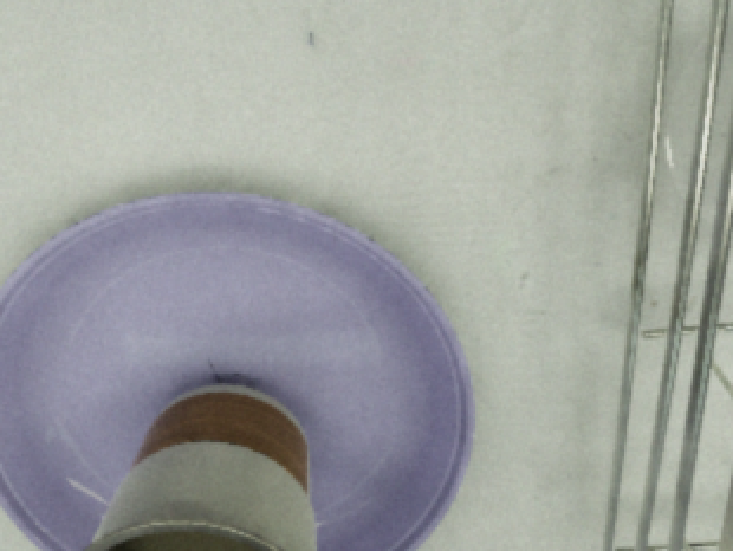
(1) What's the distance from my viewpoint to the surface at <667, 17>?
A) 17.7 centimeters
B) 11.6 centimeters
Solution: A
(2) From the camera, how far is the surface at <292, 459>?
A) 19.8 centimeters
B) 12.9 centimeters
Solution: A
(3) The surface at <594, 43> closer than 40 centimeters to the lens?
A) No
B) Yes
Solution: B
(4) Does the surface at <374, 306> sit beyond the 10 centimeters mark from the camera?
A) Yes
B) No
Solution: A
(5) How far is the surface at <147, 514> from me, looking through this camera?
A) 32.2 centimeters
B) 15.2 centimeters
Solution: B
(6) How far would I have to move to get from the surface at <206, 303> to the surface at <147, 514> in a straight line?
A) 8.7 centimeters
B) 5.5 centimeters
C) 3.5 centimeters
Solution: A
